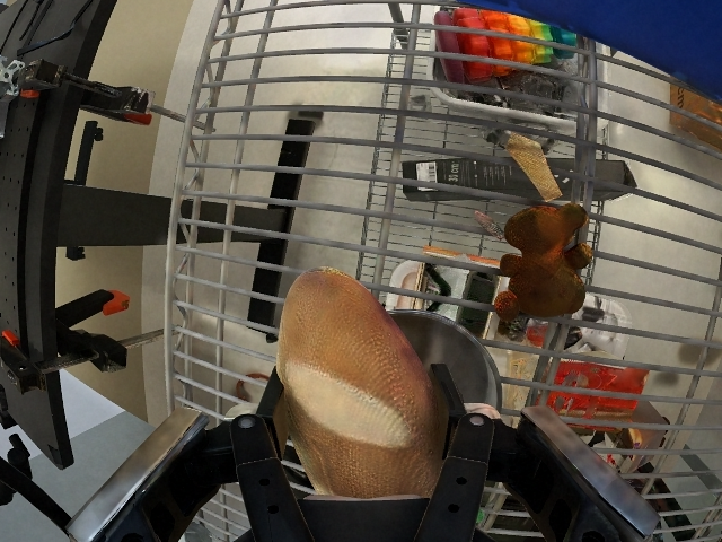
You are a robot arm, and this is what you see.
(1) Out of the brown toy located at [531, 293] and the spot at pixel [622, 414], which is closer in?
Solution: brown toy located at [531, 293]
(2) For this image, is the spot at pixel [452, 484] less than 10 centimetres away from the camera? Return a boolean.
Solution: True
(3) Find the distance between the spot at pixel [487, 293] and the camera. Measure in cm. Leave out the unit.
Solution: 54.0
(4) How far do you reckon the brown toy located at [531, 293] is from the spot at pixel [434, 77], in cm? Leave out the unit.
Solution: 58.0
(5) Between the spot at pixel [434, 77] and the spot at pixel [595, 119], what's closest to the camera?
Solution: spot at pixel [595, 119]
(6) Is it more than 20 centimetres from the camera to the spot at pixel [522, 232]? Return a boolean.
Solution: False
